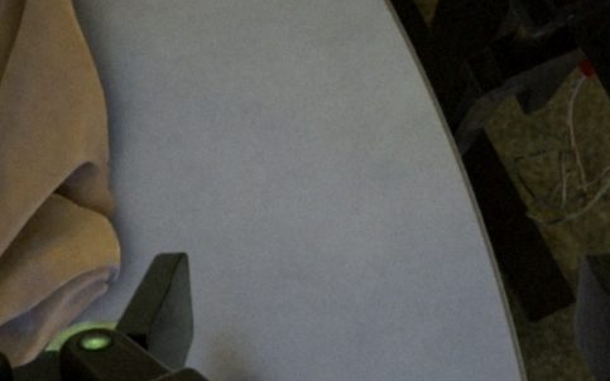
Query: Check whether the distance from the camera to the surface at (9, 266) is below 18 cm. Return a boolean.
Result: False
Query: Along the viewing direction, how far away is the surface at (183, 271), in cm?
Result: The depth is 17.0 cm.
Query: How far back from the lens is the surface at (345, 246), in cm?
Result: Roughly 35.4 cm from the viewpoint.
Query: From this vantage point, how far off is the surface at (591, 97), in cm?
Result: The camera is 109.4 cm from the surface at (591, 97).
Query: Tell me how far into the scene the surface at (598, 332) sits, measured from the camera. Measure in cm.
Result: The depth is 15.6 cm.
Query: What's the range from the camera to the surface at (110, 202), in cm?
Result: Maybe 36.0 cm.
